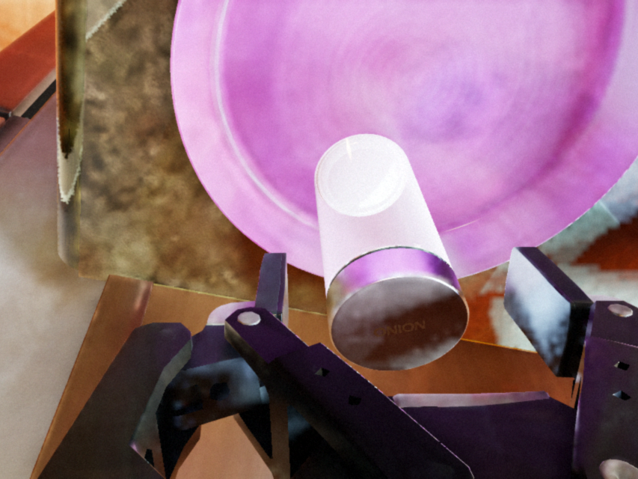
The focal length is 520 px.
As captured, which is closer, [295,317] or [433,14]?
[433,14]

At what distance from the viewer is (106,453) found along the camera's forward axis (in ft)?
0.257

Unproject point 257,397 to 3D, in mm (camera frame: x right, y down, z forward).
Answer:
(-14, 36, 117)

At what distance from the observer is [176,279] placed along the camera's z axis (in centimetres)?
26.8

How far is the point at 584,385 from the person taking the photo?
0.089 meters

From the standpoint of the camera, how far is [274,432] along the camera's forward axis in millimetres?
101

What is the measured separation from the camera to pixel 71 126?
21.5 centimetres

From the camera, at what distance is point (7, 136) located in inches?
15.43

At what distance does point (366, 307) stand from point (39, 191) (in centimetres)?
28.6

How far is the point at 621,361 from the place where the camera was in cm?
9.5

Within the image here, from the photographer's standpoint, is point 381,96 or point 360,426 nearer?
point 360,426

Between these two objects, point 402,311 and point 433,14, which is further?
point 433,14

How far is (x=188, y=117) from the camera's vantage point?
19.3cm

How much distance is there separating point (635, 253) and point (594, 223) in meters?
0.035

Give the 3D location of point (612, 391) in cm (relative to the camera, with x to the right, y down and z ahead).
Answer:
(4.8, 2.5, 8.7)

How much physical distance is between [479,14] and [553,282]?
111 millimetres

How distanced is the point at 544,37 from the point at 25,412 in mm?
270
